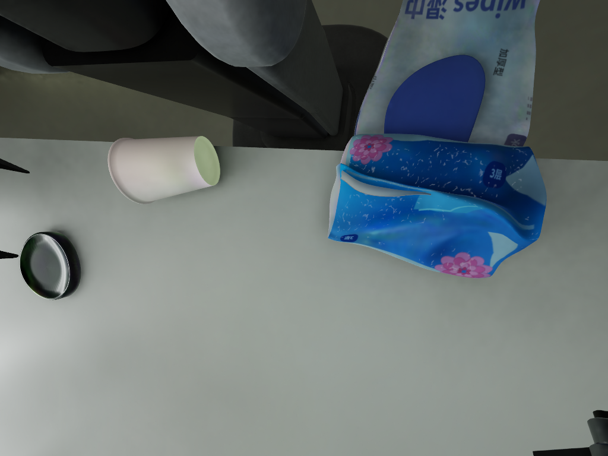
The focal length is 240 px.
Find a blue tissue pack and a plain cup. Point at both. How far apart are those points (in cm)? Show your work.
Blue tissue pack: pixel (466, 191), depth ≈ 18.0 cm
Plain cup: pixel (192, 161), depth ≈ 23.6 cm
Difference in the image plane ≈ 23.6 cm
Depth difference = 23.6 − 18.0 = 5.6 cm
Total distance = √(difference in the image plane² + depth difference²) = √(23.6² + 5.6²) = 24.3 cm
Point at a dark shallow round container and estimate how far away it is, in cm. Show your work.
Location: (48, 276)
Edge pixels: (41, 232), (58, 299)
Apparent span = √((58 − 41)² + (299 − 232)²) = 69 px
True span ≈ 10.2 cm
Distance from the camera = focal length × true span ÷ apparent span = 240 × 10.2 ÷ 69 = 35.5 cm
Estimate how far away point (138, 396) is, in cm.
34.5
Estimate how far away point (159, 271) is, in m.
0.32
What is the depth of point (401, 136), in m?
0.21
